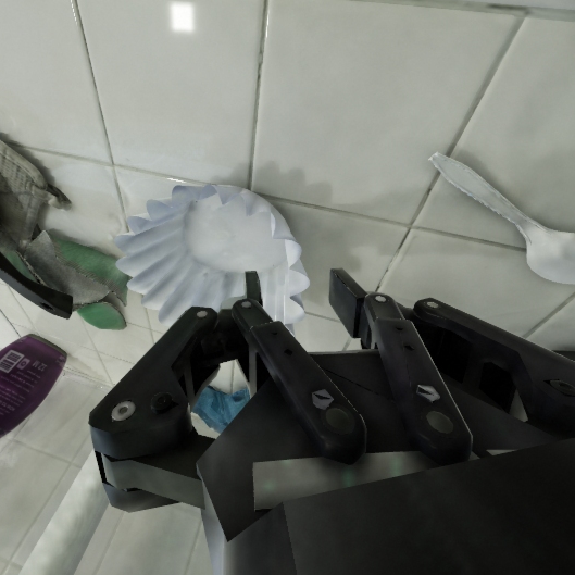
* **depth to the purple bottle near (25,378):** 41.6 cm.
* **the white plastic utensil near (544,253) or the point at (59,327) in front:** The white plastic utensil near (544,253).
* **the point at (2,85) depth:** 16.2 cm.
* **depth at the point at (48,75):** 15.5 cm.
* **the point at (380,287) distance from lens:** 24.6 cm.
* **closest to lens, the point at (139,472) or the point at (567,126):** The point at (139,472).
